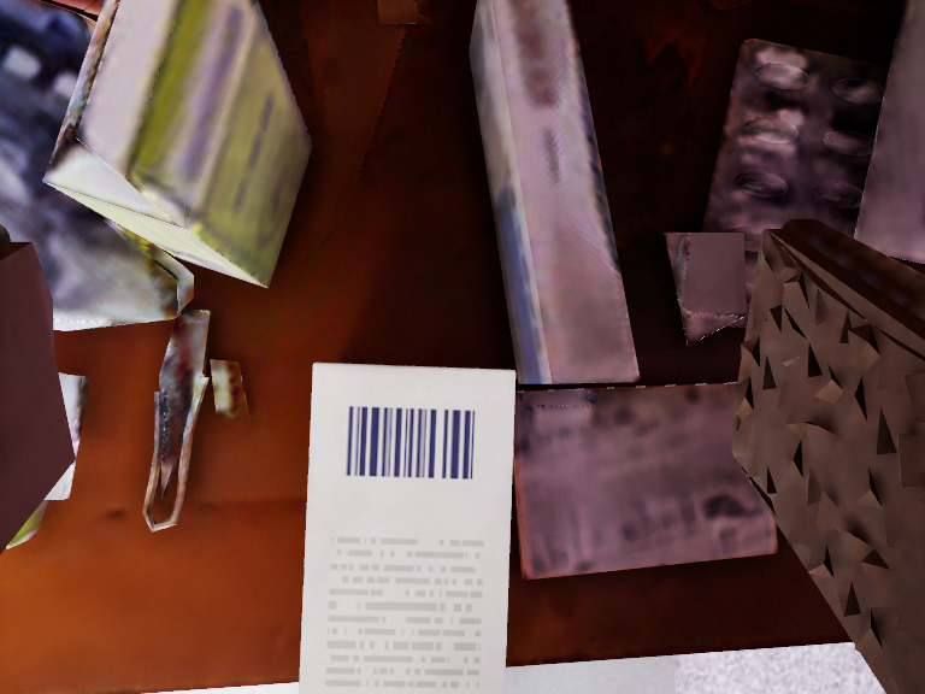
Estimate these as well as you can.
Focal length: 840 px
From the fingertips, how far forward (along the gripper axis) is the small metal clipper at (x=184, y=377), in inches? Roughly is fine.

6 in

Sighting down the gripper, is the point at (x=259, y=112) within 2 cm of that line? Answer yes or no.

no

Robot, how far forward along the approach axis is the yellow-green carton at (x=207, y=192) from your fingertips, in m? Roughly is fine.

0.08 m

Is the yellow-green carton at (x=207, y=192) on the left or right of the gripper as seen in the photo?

left

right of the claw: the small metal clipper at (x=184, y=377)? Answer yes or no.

no

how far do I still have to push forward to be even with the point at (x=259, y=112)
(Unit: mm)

111 mm

